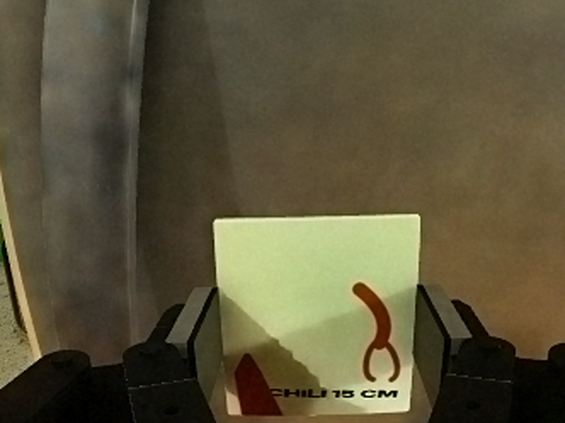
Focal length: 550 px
> depth of the spot at pixel <472, 22>
Round it.
19 cm
> Is the flat rectangular block @ <337, 284> nearer to the point the photo was taken from than the spot at pixel <553, 383>? Answer yes or no.
No
> Give the depth of the spot at pixel <174, 259> relative to the camera. Round it.
25 cm
> Let me know the depth of the spot at pixel <160, 386>. Round it.
9 cm
> How far is the spot at pixel <143, 308> from me, looking through this camera? Round it.
27 cm
> Tell me if the spot at pixel <559, 405> is farther away than the spot at pixel <99, 248>. Answer yes or no.
No
> how far apart the flat rectangular block @ <337, 284> and the spot at pixel <160, 386>
Round it.
7 cm
